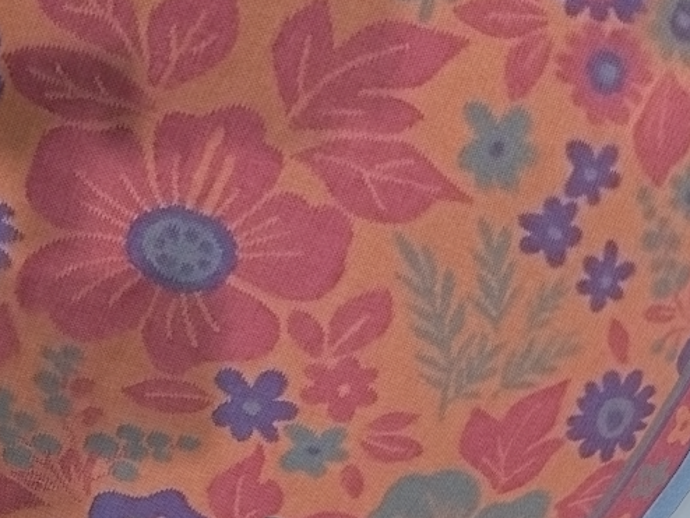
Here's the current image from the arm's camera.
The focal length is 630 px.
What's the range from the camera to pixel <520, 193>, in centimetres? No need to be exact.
25 centimetres
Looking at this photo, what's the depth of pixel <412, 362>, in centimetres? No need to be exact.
26 centimetres
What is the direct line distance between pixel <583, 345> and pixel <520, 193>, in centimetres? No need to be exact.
8 centimetres
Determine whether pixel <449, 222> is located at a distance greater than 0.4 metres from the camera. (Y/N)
N
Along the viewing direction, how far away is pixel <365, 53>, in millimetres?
214 millimetres
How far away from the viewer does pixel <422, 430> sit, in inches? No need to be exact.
11 inches
